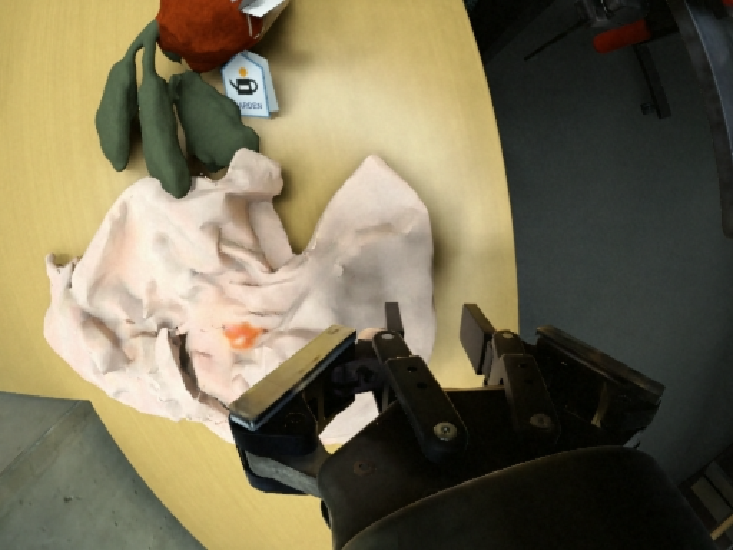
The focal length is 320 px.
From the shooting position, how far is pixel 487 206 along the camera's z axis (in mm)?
196

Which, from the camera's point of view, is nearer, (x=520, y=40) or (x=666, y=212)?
(x=520, y=40)

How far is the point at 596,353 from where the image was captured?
0.097 meters

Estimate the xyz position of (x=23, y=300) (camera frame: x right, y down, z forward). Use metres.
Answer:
(-0.407, 0.030, 0.229)

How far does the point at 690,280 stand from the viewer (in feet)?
3.168

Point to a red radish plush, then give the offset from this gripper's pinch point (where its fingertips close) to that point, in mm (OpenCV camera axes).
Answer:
(181, 36), offset (-128, -145, -56)

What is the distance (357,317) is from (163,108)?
0.168m

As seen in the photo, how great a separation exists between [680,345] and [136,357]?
6.498 feet

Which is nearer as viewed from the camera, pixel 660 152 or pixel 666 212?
pixel 660 152

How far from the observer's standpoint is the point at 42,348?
0.809 ft

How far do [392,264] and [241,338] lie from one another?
0.349ft

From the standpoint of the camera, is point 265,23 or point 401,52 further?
point 401,52

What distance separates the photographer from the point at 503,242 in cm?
20.2

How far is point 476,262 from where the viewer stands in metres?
0.207

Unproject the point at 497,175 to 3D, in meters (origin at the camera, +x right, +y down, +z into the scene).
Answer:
(0.084, -0.064, 0.190)

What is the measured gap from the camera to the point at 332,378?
0.384ft

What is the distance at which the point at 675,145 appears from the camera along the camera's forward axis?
810mm

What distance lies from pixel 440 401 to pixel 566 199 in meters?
1.080
